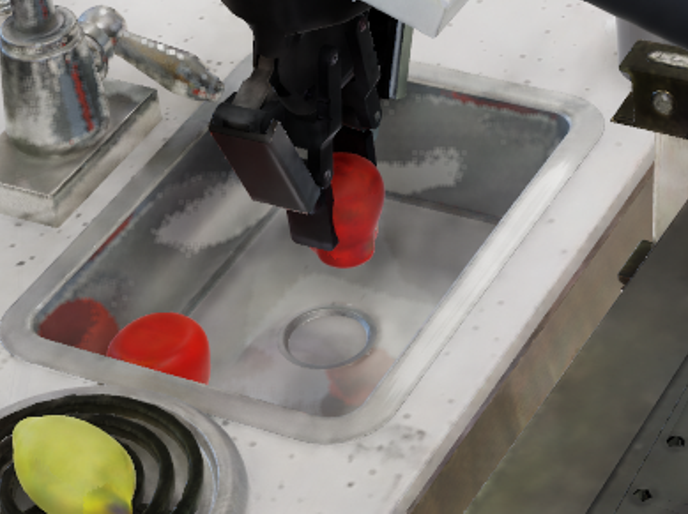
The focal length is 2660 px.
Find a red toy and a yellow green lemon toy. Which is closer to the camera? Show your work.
Red toy: pixel (356, 204), depth ~ 116.2 cm
Yellow green lemon toy: pixel (76, 483), depth ~ 98.2 cm
Comparison: 98.2 < 116.2
Answer: yellow green lemon toy
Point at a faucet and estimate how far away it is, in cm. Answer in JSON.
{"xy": [34, 20], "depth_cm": 116.9}
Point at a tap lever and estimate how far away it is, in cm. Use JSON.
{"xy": [188, 71], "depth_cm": 121.4}
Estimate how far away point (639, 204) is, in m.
1.17
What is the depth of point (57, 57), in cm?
117.1
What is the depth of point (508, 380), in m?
1.08
